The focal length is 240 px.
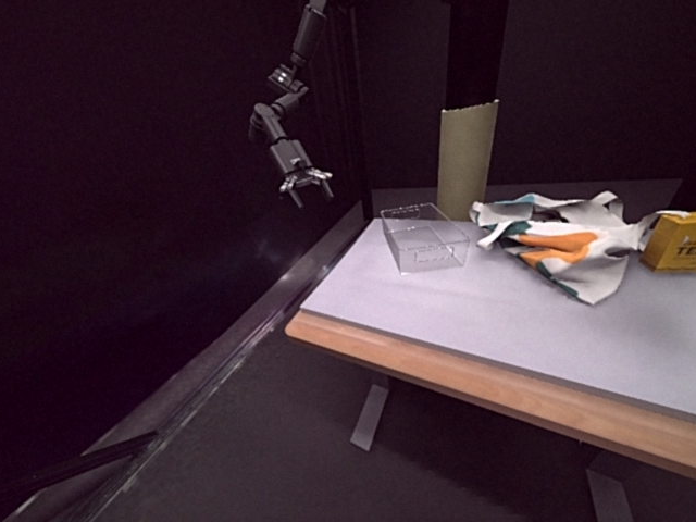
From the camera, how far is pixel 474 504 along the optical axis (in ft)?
2.44

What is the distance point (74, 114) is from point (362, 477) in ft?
5.26

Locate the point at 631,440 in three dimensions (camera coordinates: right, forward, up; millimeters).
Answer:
(327, 325, -212)

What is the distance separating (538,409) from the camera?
36.0 centimetres

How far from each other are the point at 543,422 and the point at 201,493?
3.497 feet

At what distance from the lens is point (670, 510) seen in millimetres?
720

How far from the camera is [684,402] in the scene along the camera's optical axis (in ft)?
1.11

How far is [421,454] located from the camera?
849mm

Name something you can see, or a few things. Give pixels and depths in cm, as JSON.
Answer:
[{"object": "clear plastic bin", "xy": [405, 237], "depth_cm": 77.1}, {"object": "yellow drink carton", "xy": [671, 234], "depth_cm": 49.4}, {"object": "white tote bag", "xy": [572, 255], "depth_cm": 50.2}]

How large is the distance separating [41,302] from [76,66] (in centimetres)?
85.1

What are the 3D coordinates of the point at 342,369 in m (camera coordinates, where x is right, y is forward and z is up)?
(-0.047, 1.142, -0.508)

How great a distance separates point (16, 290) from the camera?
27.42 inches

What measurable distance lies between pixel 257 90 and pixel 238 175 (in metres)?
0.56

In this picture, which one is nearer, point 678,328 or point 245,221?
point 678,328

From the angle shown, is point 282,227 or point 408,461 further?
point 282,227

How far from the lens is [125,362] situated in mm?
1003

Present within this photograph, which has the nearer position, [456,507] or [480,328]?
[480,328]

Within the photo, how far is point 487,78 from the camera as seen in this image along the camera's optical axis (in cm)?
73.1
